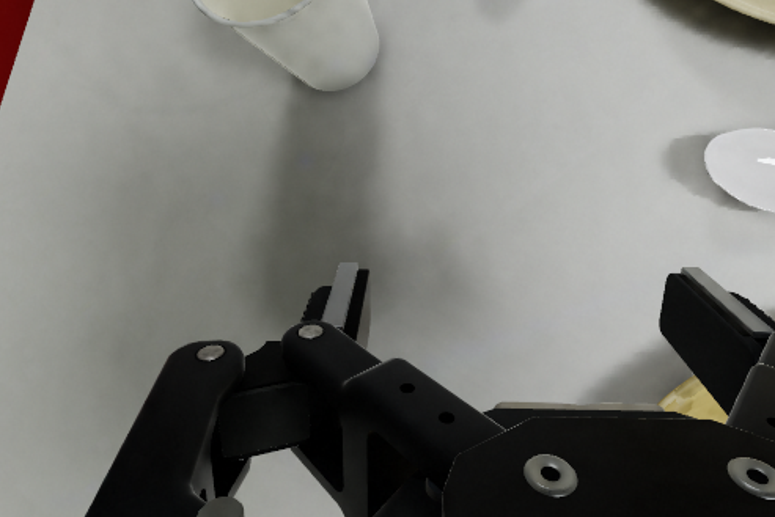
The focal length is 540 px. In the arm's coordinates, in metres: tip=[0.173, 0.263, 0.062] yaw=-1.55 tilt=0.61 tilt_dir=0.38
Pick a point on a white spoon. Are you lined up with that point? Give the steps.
White spoon: pixel (755, 176)
Where the gripper would land if lowered straight down: (521, 297)
Gap right in the picture: about 0.107 m
Gap up in the picture: about 0.053 m
Picture right, in the arm's axes = (cos(yaw), sin(yaw)) = (cos(-1.55), sin(-1.55)) = (0.021, -1.000)
Picture up, in the arm's axes = (-sin(yaw), cos(yaw)) = (1.000, 0.021)
Move = gap right * picture right + gap up * picture up = 0.107 * (0.021, -1.000) + 0.053 * (1.000, 0.021) = (0.055, -0.106) m
Target = tip + move = (0.173, 0.263) + (0.055, -0.106) = (0.228, 0.157) m
Length of the move = sqrt(0.055^2 + (-0.106)^2) = 0.119 m
Lined up (within 0.02 m)? 0.119 >= 0.02, so no
